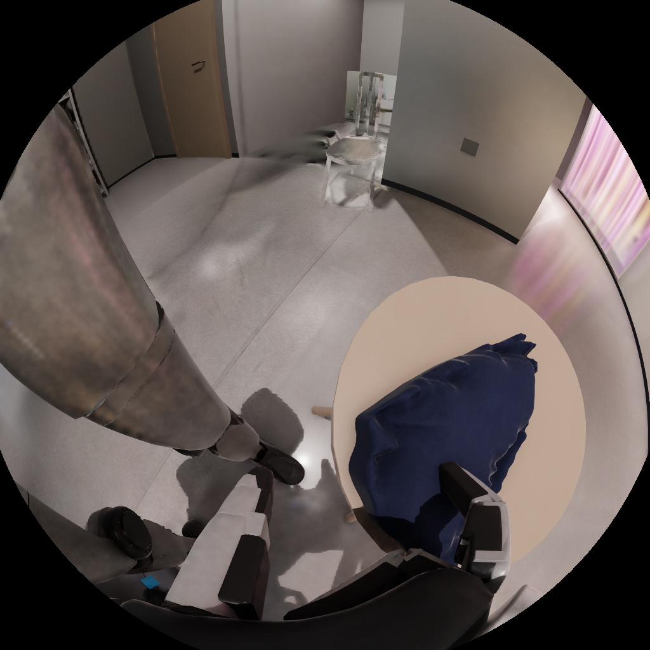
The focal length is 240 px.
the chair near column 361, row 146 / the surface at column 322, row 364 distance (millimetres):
1075
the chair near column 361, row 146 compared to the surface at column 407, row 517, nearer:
surface at column 407, row 517
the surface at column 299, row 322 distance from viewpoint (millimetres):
772
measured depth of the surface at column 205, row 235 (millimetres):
1030
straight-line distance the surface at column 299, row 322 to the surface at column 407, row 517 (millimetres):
698
